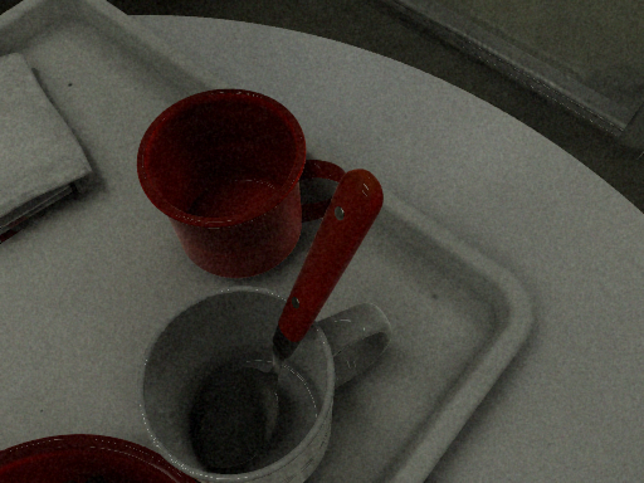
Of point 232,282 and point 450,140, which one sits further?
point 450,140

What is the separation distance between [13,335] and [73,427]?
72mm

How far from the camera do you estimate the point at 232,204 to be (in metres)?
0.383

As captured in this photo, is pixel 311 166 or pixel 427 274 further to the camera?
pixel 427 274

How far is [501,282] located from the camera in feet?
1.087

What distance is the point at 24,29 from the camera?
17.79 inches

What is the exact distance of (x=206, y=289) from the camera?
14.00 inches

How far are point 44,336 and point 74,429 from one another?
0.062m

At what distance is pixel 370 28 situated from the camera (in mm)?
1541

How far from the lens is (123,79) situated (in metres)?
0.441

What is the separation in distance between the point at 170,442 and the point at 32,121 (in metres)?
0.262

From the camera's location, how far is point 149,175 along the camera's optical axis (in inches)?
11.84

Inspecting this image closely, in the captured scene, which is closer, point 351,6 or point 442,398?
point 442,398

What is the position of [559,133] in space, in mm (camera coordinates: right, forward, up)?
(568, 1360, 257)

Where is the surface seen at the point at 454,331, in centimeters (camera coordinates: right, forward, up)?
(8.0, 34.2, -5.4)

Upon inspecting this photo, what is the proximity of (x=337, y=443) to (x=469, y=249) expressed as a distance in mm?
136

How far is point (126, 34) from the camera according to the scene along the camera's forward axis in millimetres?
437
